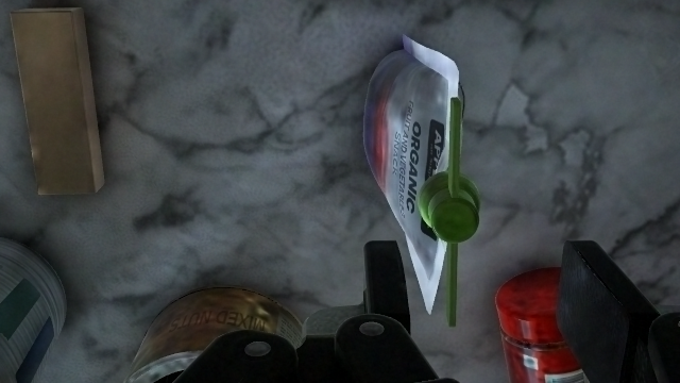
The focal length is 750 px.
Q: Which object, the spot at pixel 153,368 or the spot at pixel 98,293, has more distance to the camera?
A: The spot at pixel 98,293, I'd say.
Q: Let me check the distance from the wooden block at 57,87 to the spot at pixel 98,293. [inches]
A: Looks like 4.0 in.
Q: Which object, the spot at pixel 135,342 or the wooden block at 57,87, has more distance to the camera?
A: The spot at pixel 135,342 is further.
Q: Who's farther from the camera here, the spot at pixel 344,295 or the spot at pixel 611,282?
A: I'd go with the spot at pixel 344,295.
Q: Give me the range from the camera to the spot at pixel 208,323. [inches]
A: 12.3 in.
